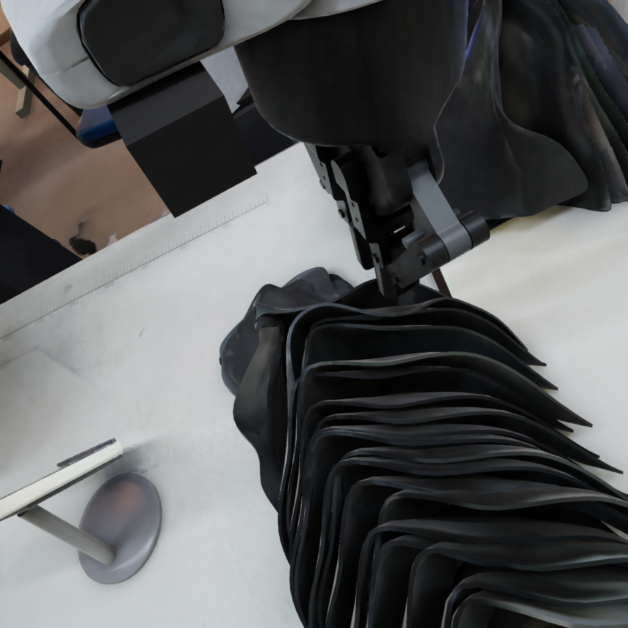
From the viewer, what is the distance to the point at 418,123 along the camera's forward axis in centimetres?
16.4

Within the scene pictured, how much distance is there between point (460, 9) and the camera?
14.7cm

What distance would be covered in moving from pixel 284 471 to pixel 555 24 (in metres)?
0.297

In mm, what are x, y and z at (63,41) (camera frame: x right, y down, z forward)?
(-52, -56, 107)

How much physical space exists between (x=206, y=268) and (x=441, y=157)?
36.4 centimetres

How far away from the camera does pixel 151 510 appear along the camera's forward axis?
406mm

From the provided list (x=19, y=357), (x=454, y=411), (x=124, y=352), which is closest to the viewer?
(x=454, y=411)

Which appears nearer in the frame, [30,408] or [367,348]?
[367,348]

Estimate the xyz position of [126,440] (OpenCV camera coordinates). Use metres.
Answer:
(-0.165, 0.111, 0.457)

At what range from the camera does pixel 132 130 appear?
0.389ft

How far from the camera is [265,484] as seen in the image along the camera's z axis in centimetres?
29.7

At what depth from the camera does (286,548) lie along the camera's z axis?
0.260 m

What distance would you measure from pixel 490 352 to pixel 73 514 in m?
0.372

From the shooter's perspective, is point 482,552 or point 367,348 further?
point 367,348

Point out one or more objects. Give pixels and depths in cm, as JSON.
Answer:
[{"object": "phone stand", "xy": [132, 504], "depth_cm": 41.4}]

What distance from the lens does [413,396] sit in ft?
0.777

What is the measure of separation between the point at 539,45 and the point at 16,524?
1.833 feet

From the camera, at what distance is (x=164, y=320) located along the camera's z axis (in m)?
0.503
